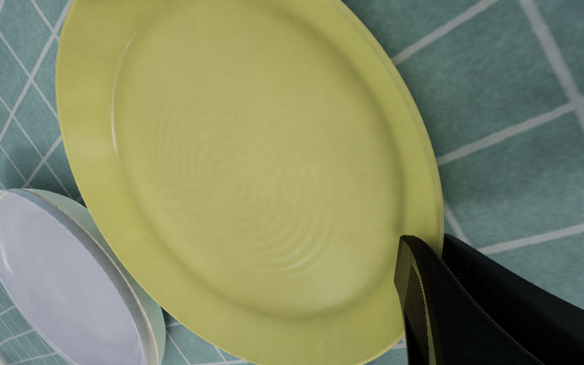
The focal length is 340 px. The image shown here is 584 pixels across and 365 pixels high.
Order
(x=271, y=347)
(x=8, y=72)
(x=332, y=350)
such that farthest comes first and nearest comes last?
(x=8, y=72) > (x=271, y=347) > (x=332, y=350)

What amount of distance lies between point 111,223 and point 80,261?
0.102 metres

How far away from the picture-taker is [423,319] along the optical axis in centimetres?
9.2

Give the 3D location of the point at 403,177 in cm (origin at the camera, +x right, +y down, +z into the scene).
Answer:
(3.9, -0.2, 11.8)

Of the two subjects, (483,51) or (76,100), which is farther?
(76,100)

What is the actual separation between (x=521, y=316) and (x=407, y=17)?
0.304 ft

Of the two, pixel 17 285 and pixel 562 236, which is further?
pixel 17 285

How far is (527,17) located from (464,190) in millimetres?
57

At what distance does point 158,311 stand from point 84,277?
8.6 cm

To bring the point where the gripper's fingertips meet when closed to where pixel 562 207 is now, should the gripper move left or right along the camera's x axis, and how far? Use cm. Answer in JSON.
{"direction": "right", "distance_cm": 4.6}

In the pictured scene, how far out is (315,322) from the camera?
16.8 centimetres

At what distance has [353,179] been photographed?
12.9 centimetres

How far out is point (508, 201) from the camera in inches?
4.68

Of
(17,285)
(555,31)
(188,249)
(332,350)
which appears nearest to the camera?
(555,31)

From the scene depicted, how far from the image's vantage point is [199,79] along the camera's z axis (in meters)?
0.145

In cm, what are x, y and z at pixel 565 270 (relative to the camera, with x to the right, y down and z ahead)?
(9.7, 3.1, 11.9)

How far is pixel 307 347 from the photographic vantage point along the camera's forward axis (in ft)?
0.538

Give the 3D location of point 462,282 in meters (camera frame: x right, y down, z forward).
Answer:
(0.049, 0.029, 0.096)

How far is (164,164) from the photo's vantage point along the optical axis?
0.179 metres

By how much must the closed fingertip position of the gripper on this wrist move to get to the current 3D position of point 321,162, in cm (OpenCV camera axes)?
(-3.2, -3.3, 1.8)

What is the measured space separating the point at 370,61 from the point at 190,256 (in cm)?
15.6

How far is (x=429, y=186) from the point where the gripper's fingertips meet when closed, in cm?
2.9

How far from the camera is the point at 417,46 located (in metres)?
0.113

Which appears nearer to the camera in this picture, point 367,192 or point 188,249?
point 367,192

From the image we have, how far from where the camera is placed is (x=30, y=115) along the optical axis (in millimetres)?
240

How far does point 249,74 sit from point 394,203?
7.5 centimetres

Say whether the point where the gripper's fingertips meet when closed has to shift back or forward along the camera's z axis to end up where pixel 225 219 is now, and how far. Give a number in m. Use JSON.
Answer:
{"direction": "forward", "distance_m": 0.059}
